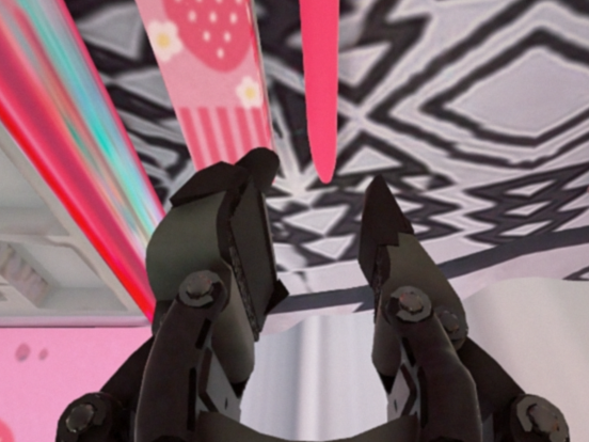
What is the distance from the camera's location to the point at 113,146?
19.2 centimetres

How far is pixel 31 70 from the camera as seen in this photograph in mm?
140

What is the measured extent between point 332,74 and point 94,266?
0.510ft

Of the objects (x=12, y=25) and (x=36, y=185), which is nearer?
(x=12, y=25)

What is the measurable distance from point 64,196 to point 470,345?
0.516 ft

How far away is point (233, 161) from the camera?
195 millimetres

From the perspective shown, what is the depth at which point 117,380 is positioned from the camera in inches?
3.43

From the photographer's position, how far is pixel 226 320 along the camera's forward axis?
8.6 centimetres

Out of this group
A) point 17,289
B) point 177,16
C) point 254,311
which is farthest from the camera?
point 17,289

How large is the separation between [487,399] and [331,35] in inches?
5.28

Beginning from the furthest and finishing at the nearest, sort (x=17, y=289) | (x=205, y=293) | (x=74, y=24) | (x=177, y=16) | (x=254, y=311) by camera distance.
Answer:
1. (x=17, y=289)
2. (x=74, y=24)
3. (x=177, y=16)
4. (x=254, y=311)
5. (x=205, y=293)

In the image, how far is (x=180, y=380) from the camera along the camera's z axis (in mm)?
67

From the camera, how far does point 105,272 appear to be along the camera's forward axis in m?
0.21

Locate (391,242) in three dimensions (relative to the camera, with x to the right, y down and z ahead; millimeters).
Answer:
(27, 6, 104)

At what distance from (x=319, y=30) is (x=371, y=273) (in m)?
0.10

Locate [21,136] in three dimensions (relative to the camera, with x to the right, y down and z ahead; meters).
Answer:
(-0.096, -0.030, 0.136)

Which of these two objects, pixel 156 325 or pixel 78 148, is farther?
pixel 78 148

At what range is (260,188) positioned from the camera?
0.331ft

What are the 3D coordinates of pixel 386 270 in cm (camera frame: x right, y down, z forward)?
(2.4, 1.3, 9.9)

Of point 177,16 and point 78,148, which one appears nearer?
point 177,16

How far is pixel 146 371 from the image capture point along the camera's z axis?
0.07m

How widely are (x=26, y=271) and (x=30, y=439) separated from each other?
94 millimetres

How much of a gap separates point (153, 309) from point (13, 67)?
148 mm
